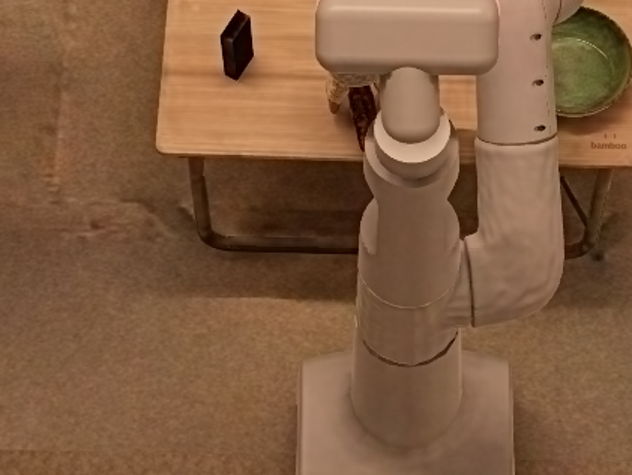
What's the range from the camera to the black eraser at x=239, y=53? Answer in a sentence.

The distance between the lens and the black eraser at x=239, y=53 is 3.46 m.

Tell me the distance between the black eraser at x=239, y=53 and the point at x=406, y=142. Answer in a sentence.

Taking depth into account, the black eraser at x=239, y=53 and the point at x=406, y=142 are 0.96 m apart.

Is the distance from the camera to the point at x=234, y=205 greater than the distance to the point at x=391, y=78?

Yes

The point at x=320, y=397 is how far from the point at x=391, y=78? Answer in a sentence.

The estimated distance from the point at x=320, y=397 to the point at x=391, y=78 is 1.06 m.

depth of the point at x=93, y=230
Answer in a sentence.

In this image, the depth of the point at x=93, y=230 is roughly 3.91 m.

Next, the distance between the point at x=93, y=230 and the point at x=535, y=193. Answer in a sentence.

The estimated distance from the point at x=535, y=193 to the point at x=93, y=230 is 1.22 m.

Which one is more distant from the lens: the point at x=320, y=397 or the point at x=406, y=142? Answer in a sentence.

Of the point at x=320, y=397 and the point at x=406, y=142, the one with the larger depth is the point at x=320, y=397.

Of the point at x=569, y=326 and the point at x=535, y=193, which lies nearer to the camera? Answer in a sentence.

Out of the point at x=569, y=326 and the point at x=535, y=193, closest to the camera is the point at x=535, y=193.

